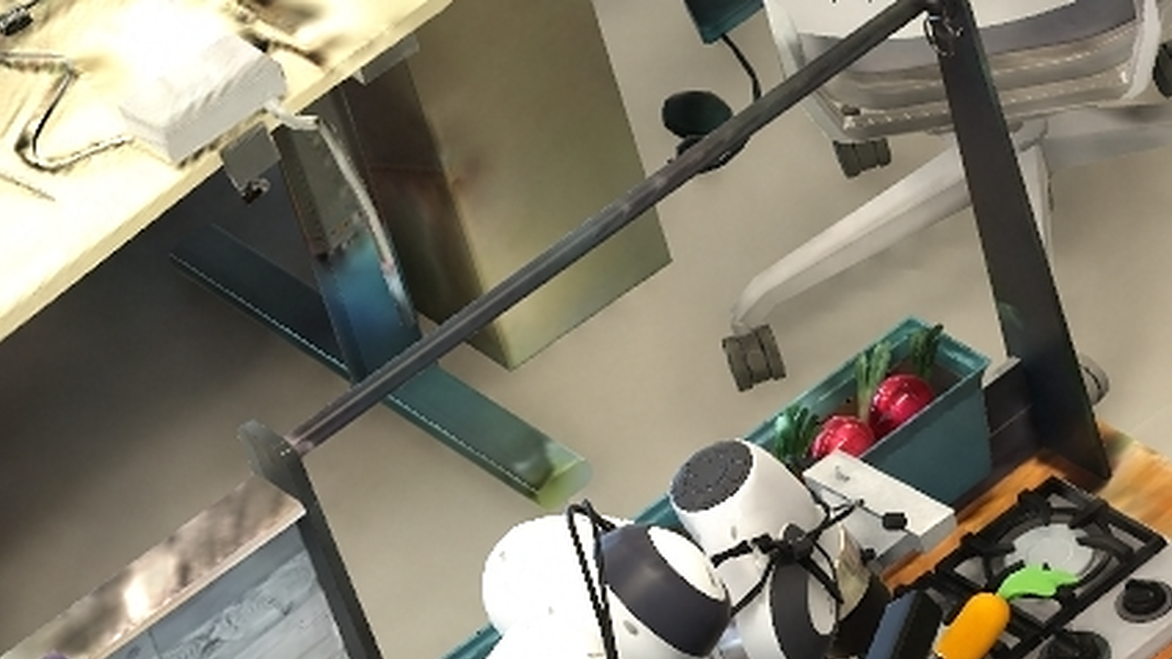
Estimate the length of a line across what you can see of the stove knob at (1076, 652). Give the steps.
Physical size: about 4.2 cm
Endpoints: (1048, 646), (1100, 658)
Apparent size = sqrt((1100 - 1048)^2 + (658 - 646)^2) = 53 px
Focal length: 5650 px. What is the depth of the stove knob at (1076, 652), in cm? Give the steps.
Distance from the camera = focal length * physical size / apparent size = 5650 * 4.2 / 53 = 447.7 cm
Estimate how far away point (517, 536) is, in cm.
385.9
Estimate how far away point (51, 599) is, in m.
5.91
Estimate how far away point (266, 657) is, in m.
4.27
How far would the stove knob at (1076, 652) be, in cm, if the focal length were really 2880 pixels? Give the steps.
Distance from the camera = focal length * physical size / apparent size = 2880 * 4.2 / 53 = 228.2 cm
